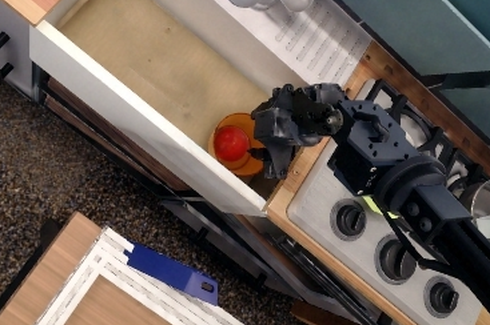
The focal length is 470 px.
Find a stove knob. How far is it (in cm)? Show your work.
Pixel: (346, 215)
Edge pixels: (351, 205), (351, 237)
Span in the image = 237 - 205 = 32 px
Physical span ≈ 3.6 cm
Distance from the camera = focal length · physical span / span in the image = 470 · 3.6 / 32 = 52.9 cm
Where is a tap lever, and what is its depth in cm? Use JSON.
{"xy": [293, 3], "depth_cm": 52.4}
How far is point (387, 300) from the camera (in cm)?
55.7
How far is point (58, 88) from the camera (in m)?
0.768
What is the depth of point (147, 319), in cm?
46.9
